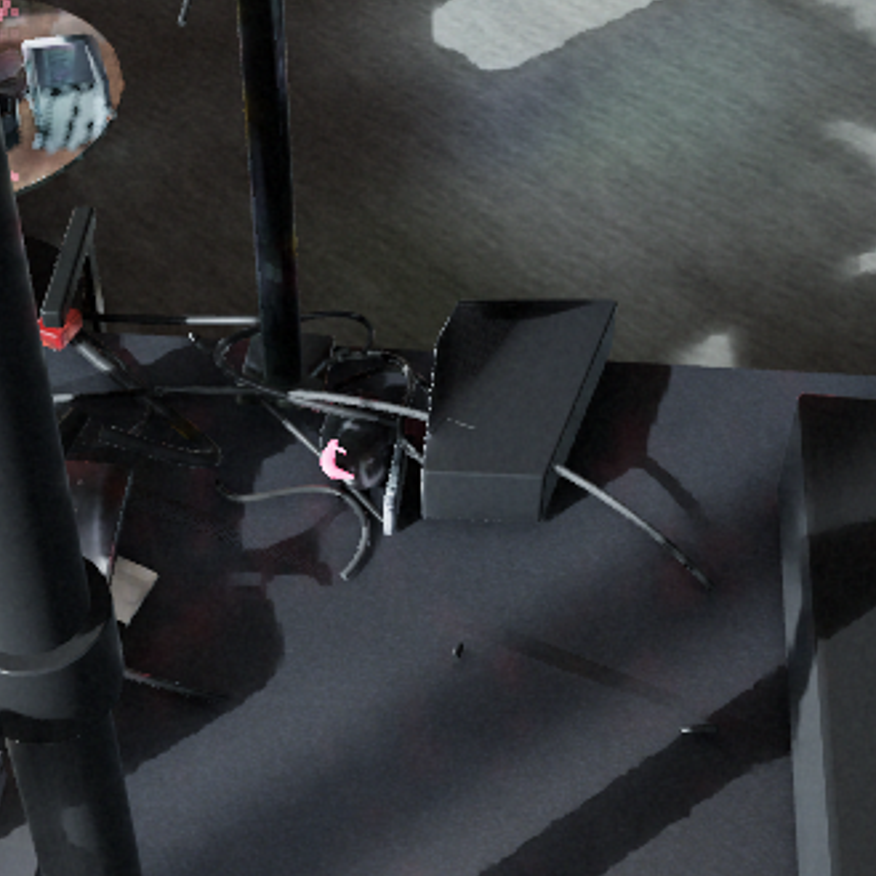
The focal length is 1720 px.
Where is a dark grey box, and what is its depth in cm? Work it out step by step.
Location: (504, 469)
Opposite edges: (431, 398), (582, 415)
Span in pixels = √((582 − 431)² + (415 − 398)²) = 152 px
Real span ≈ 10.1 cm
Depth = focal length × real span ÷ span in pixels = 1720 × 10.1 ÷ 152 = 114.3 cm
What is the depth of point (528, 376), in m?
1.141
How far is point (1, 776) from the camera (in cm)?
97.2
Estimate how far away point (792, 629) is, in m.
1.005
